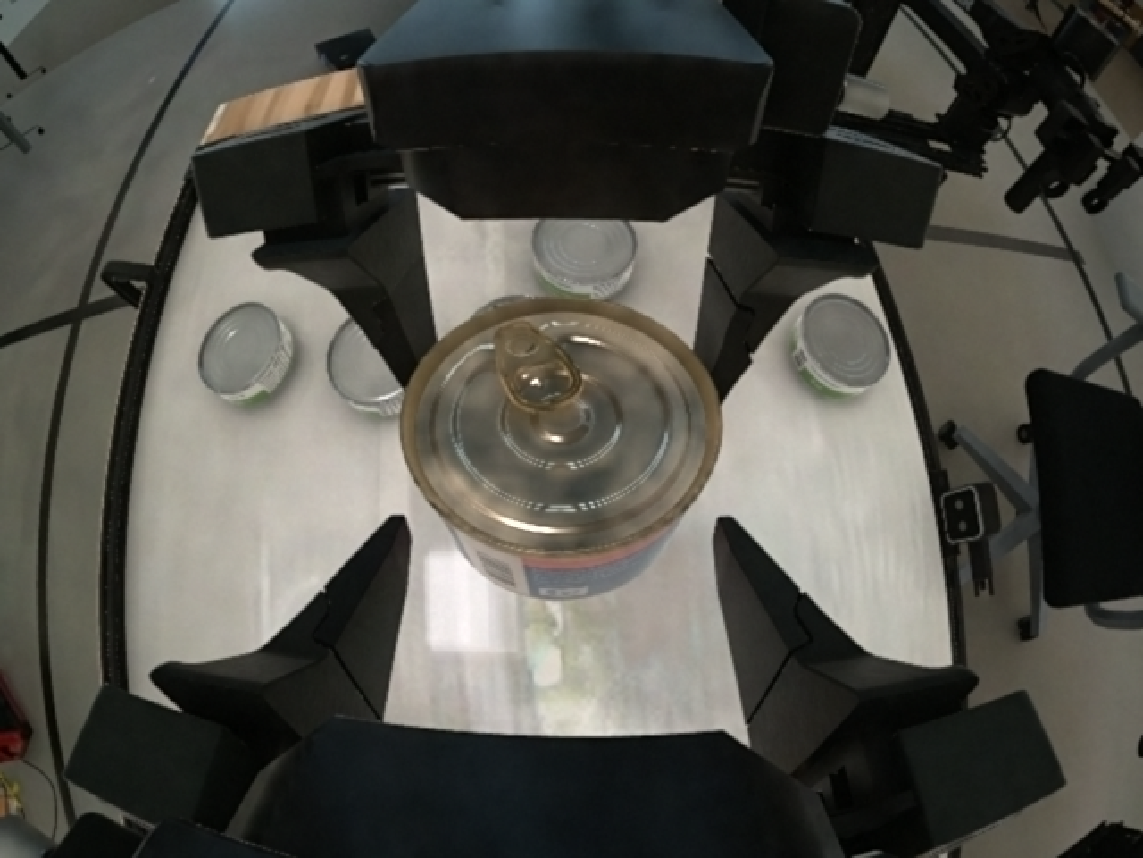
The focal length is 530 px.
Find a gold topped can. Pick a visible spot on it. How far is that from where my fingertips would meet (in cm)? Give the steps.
Where the fingertips would meet: at (563, 532), depth ≈ 14.2 cm
Gold topped can: at (561, 437), depth ≈ 13.9 cm
Ahead = object depth - fingertip depth = 13.9 - 14.2 = -0.3 cm
Right of the fingertips ≈ 0.0 cm
Down from the fingertips ≈ -2.6 cm
Straight-line distance = √(ahead² + right² + down²) = √((-0.3)² + 0.0² + (-2.6)²) = 2.6 cm
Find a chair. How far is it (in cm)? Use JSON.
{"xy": [1090, 492], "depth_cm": 70.4}
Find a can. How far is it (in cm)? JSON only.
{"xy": [259, 342], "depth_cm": 38.3}
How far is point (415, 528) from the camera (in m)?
0.373
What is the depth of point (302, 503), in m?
0.376
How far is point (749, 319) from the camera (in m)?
0.133
